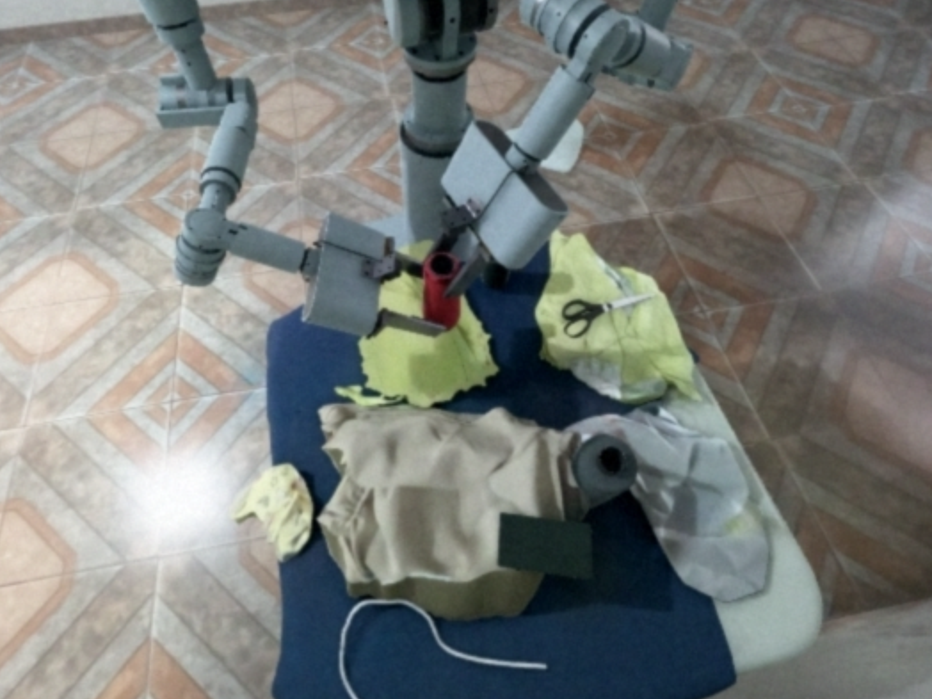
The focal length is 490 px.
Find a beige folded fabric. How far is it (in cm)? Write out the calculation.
Position in the image: (417, 530)
Edge pixels: (322, 510), (584, 514)
Size in pixels = sqrt((584 - 322)**2 + (514 - 510)**2) = 262 px
Physical size ~ 34.8 cm
Distance = focal length * physical size / size in pixels = 490 * 34.8 / 262 = 65.1 cm
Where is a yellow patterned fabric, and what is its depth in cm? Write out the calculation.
Position in the image: (278, 490)
Edge pixels: (250, 482), (309, 533)
Size in pixels = sqrt((309 - 250)**2 + (533 - 482)**2) = 78 px
Physical size ~ 12.0 cm
Distance = focal length * physical size / size in pixels = 490 * 12.0 / 78 = 75.4 cm
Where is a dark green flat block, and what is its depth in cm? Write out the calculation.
Position in the image: (530, 552)
Edge pixels: (498, 539), (591, 551)
Size in pixels = sqrt((591 - 498)**2 + (551 - 539)**2) = 94 px
Physical size ~ 11.5 cm
Distance = focal length * physical size / size in pixels = 490 * 11.5 / 94 = 59.9 cm
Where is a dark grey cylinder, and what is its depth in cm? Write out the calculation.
Position in the image: (591, 466)
Edge pixels: (576, 480), (632, 452)
Size in pixels = sqrt((632 - 576)**2 + (480 - 452)**2) = 63 px
Physical size ~ 7.9 cm
Distance = focal length * physical size / size in pixels = 490 * 7.9 / 63 = 61.4 cm
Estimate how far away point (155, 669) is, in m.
1.241
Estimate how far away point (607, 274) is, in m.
0.909
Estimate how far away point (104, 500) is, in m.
1.448
